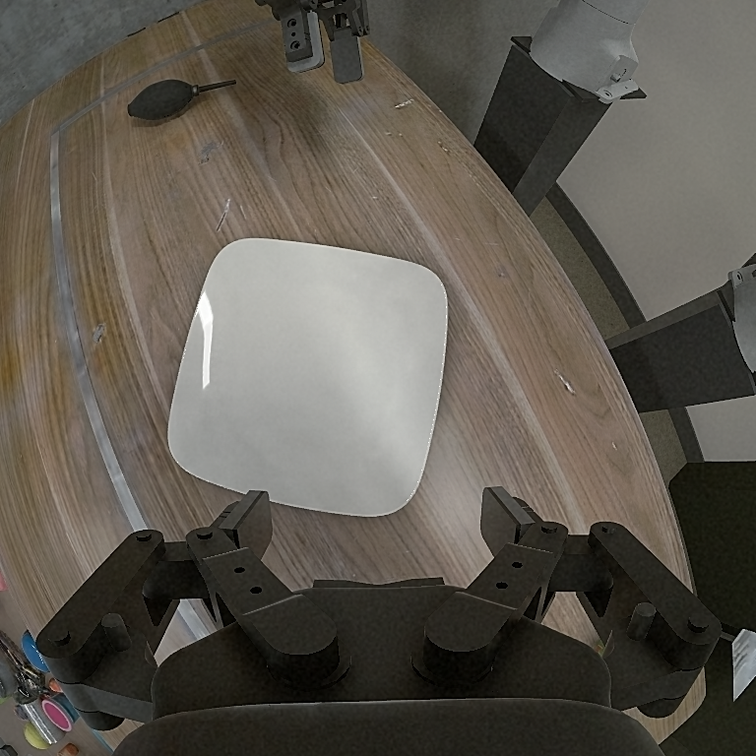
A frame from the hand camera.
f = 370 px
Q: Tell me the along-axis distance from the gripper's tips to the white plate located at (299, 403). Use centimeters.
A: Approx. 14.8 cm
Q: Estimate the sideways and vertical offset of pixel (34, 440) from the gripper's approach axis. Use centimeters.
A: Left: 36.0 cm, then down: 2.3 cm
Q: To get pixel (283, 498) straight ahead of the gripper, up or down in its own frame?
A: Down
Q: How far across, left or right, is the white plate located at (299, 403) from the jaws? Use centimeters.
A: Left: 5.9 cm
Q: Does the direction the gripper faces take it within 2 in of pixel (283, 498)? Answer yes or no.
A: No
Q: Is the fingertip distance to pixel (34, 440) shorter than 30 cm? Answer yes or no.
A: No
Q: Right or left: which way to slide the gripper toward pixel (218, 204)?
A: Left
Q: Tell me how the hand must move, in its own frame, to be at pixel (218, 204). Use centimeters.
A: Left: 15.6 cm, then up: 21.2 cm, then forward: 19.7 cm
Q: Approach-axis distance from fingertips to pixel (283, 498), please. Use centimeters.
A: Approx. 11.7 cm
